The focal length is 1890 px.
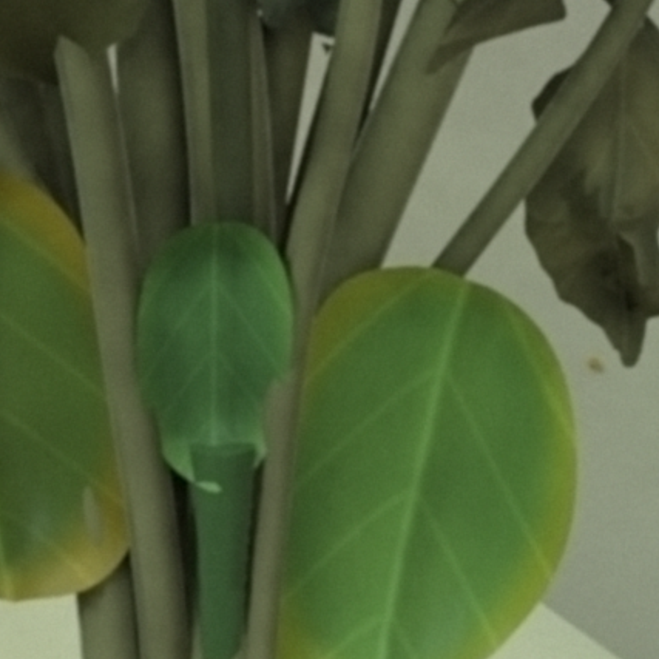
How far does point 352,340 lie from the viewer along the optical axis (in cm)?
10.3

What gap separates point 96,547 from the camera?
0.341 ft

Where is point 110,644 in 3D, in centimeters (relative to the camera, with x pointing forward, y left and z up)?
(10.4, 1.2, -1.7)

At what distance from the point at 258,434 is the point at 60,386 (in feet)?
0.037

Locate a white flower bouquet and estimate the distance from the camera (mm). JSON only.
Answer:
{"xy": [74, 307], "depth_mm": 101}

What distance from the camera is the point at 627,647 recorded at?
1.411 ft

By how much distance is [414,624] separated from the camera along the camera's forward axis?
0.107 metres

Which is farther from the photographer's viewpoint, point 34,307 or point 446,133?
point 446,133

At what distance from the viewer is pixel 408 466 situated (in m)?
0.105

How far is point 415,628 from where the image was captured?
107mm

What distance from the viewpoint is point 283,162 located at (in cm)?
10.7

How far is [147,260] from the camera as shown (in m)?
0.107

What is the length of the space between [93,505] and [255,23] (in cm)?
2.8

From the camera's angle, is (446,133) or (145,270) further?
(446,133)

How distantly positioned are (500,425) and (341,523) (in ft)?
0.034

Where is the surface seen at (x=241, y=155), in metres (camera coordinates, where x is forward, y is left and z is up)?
(0.102, 0.005, 0.009)
